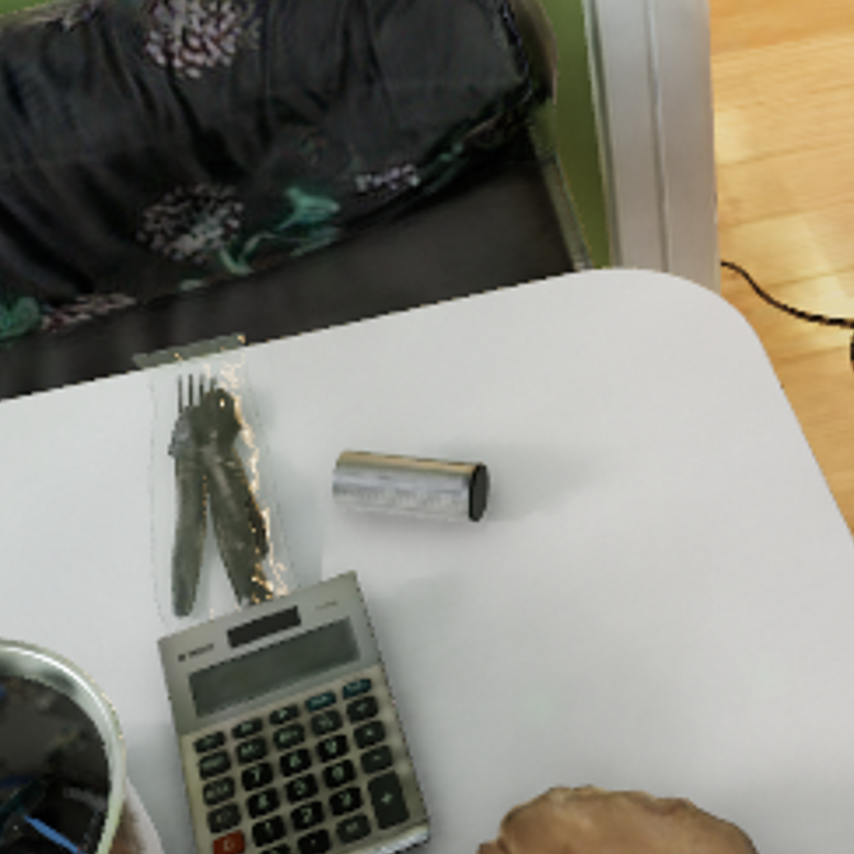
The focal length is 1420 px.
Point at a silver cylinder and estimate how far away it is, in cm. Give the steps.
Position in the image: (456, 498)
Endpoints: (332, 476), (485, 493)
Span in pixels = √((485 − 332)² + (493 − 476)²) = 154 px
True span ≈ 8.5 cm
Depth = focal length × true span ÷ span in pixels = 1420 × 8.5 ÷ 154 = 78.4 cm
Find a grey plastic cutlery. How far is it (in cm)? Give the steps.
Position in the image: (218, 491)
Endpoints: (150, 494), (272, 469)
Span in pixels = √((272 − 150)² + (494 − 469)²) = 125 px
True span ≈ 6.9 cm
Depth = focal length × true span ÷ span in pixels = 1420 × 6.9 ÷ 125 = 78.4 cm
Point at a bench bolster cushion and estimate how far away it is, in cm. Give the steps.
Position in the image: (159, 89)
Endpoints: (14, 10), (94, 318)
Span in pixels = √((94 − 14)² + (318 − 10)²) = 318 px
True span ≈ 28.5 cm
Depth = focal length × true span ÷ span in pixels = 1420 × 28.5 ÷ 318 = 127.3 cm
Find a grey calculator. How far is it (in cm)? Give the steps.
Position in the image: (320, 740)
Endpoints: (185, 776), (398, 713)
Span in pixels = √((398 − 185)² + (776 − 713)²) = 222 px
True span ≈ 10.2 cm
Depth = focal length × true span ÷ span in pixels = 1420 × 10.2 ÷ 222 = 65.2 cm
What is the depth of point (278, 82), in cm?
121.7
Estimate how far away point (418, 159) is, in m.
1.277
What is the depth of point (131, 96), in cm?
121.8
